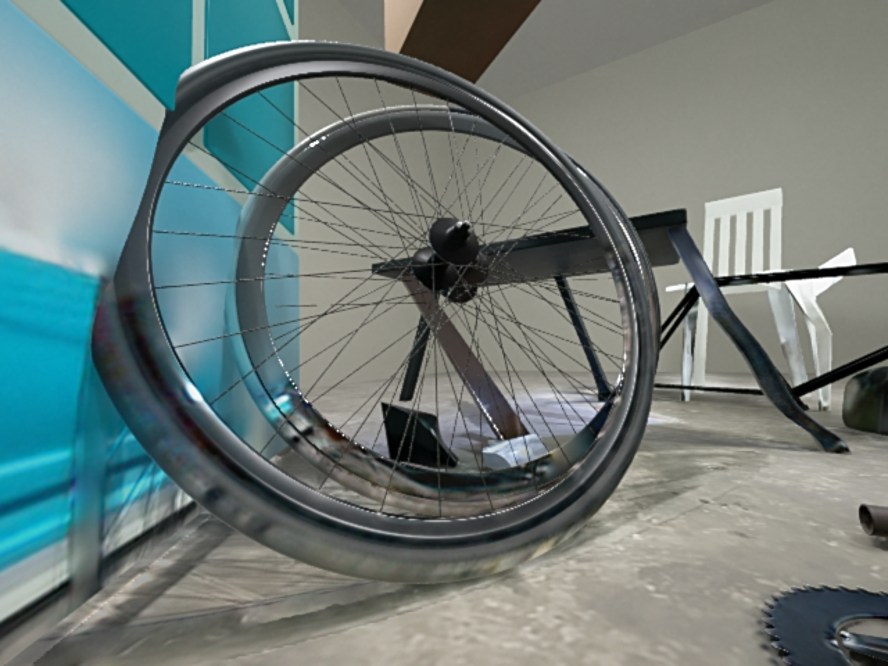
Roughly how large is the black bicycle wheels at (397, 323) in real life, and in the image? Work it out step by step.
Actual span ~ 59.0 cm
Edge pixels: (129, 232), (650, 410)
Apparent span = sqrt((650 - 129)**2 + (410 - 232)**2) = 551 px
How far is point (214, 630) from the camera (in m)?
0.278
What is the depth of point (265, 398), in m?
0.449
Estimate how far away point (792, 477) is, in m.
0.567
